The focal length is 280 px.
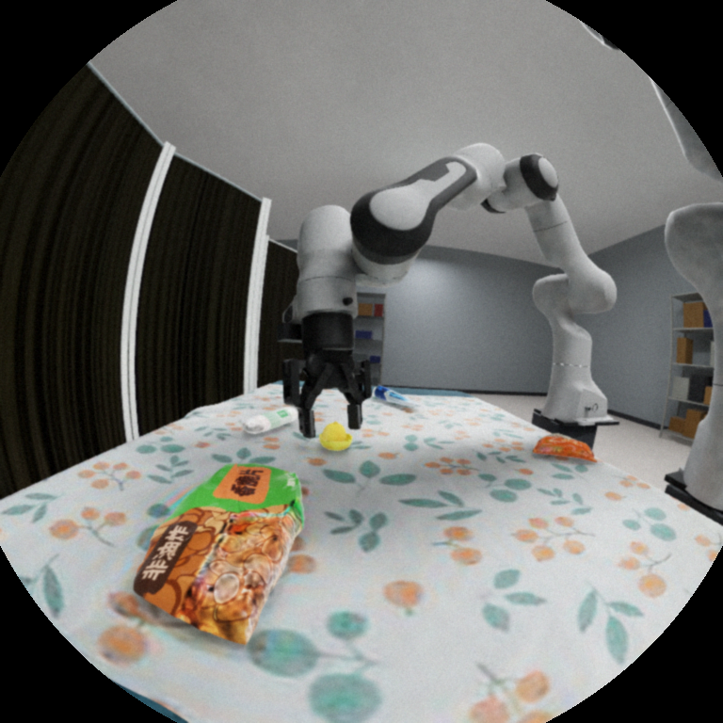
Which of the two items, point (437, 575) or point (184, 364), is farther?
point (184, 364)

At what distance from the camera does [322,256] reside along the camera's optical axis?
36.5 cm

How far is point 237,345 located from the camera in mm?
1019

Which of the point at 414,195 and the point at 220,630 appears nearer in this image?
the point at 220,630

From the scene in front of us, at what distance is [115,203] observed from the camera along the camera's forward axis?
1.424ft

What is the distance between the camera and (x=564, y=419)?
21.69 inches

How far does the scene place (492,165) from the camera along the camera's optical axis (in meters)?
0.390

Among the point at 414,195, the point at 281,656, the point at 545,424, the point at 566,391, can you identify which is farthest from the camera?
the point at 545,424

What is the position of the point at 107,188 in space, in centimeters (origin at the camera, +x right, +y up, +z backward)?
(-62.5, 42.5, -38.7)

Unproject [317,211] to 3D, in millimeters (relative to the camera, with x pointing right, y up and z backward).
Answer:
(-66, 225, -374)

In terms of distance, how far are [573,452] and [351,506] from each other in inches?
13.64

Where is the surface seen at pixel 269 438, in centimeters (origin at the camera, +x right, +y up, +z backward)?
(-14.1, -11.8, -40.4)

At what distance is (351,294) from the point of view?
37.9cm

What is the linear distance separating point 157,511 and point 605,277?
88.1 centimetres

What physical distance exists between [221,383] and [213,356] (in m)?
0.112

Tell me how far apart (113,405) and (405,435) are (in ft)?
2.454

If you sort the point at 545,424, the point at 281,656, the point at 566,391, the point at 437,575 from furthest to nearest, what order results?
the point at 545,424
the point at 566,391
the point at 437,575
the point at 281,656

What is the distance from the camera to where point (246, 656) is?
0.072m

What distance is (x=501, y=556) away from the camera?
0.517ft

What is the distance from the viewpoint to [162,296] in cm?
68.6

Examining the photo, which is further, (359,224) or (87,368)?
(87,368)

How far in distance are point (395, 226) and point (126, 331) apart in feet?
2.459

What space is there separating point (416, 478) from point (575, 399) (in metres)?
0.514
